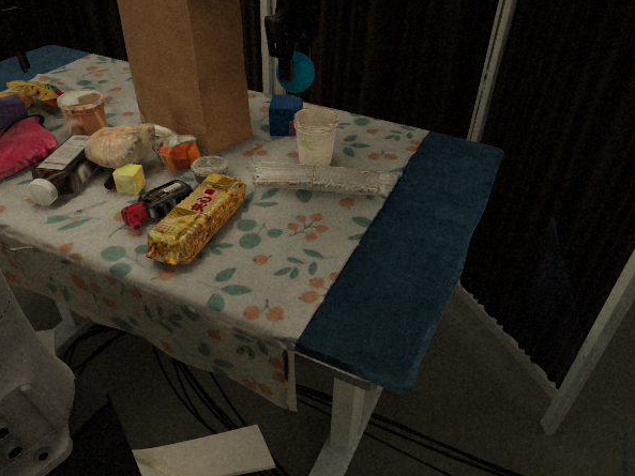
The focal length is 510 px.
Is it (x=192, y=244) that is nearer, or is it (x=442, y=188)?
(x=192, y=244)

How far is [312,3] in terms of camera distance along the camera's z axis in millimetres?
790

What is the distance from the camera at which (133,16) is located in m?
0.861

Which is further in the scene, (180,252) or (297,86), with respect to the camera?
(297,86)

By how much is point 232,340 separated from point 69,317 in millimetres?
1043

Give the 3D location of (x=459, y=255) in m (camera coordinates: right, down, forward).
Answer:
(0.198, 0.024, 0.706)

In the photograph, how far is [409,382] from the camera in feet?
1.771

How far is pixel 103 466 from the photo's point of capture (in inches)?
21.96

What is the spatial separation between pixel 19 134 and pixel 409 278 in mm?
707

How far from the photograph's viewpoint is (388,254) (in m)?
0.705

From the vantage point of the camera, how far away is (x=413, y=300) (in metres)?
0.636

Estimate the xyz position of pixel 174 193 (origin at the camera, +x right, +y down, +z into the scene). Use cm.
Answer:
(-21.2, -6.6, 75.8)

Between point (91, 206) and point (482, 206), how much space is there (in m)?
0.602

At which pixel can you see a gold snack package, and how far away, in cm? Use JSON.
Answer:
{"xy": [206, 216], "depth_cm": 69.4}

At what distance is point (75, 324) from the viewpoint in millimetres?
1477

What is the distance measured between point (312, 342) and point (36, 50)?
1168 millimetres

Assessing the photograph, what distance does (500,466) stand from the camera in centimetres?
119.6

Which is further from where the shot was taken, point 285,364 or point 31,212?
point 31,212

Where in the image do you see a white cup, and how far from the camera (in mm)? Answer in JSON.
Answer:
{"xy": [310, 143], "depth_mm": 839}
